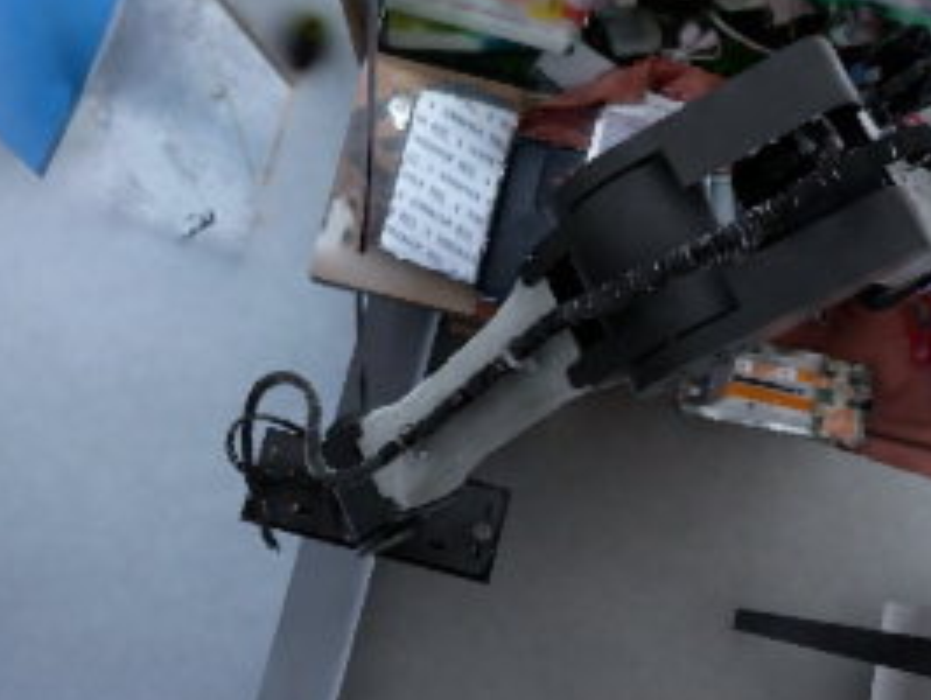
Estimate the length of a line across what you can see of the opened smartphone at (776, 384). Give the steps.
Physical span ~ 7.4 cm
Edges: (768, 429), (784, 346)
Span in the image = sqrt((784 - 768)**2 + (429 - 346)**2) = 85 px
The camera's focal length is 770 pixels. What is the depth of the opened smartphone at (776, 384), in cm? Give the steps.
Distance from the camera = focal length * physical span / span in the image = 770 * 7.4 / 85 = 67.0 cm
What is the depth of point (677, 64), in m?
0.691
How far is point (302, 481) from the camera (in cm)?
62.2
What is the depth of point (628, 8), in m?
0.691
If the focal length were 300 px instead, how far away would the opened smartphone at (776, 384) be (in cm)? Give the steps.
Distance from the camera = focal length * physical span / span in the image = 300 * 7.4 / 85 = 26.1 cm
